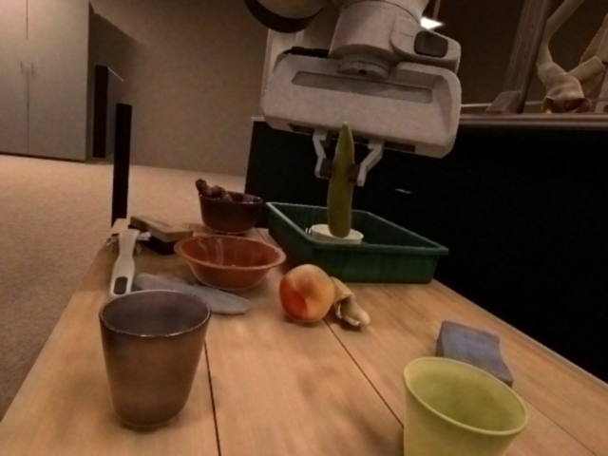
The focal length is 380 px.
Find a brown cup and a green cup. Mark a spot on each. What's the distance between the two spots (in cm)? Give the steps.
Brown cup: at (154, 327), depth ≈ 31.7 cm
Green cup: at (455, 400), depth ≈ 29.9 cm
Gap across the image ≈ 24.7 cm
Depth gap = 31.7 − 29.9 = 1.8 cm
Total distance = √(gap across the image² + depth gap²) = √(24.7² + 1.8²) = 24.8 cm
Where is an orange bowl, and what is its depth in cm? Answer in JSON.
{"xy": [241, 265], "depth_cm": 62.5}
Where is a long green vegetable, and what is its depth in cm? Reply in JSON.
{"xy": [345, 154], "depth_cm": 37.1}
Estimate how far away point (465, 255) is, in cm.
92.7
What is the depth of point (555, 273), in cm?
72.7
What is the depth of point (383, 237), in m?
0.872
